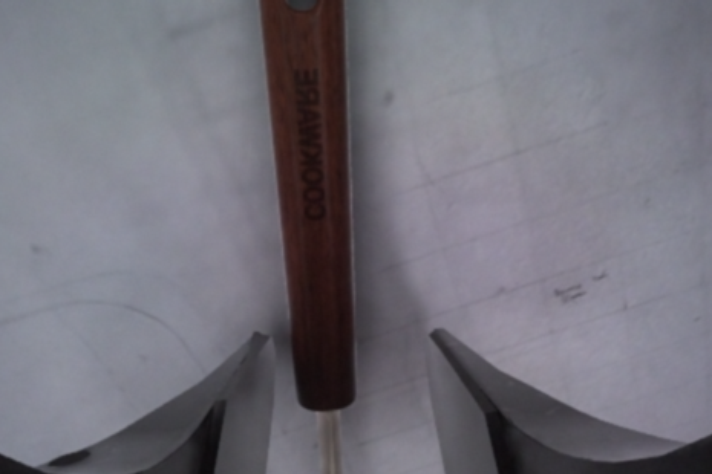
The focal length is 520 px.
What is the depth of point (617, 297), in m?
0.16
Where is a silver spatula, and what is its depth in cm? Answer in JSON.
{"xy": [305, 46], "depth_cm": 10.2}
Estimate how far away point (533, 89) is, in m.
0.13
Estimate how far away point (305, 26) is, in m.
0.10
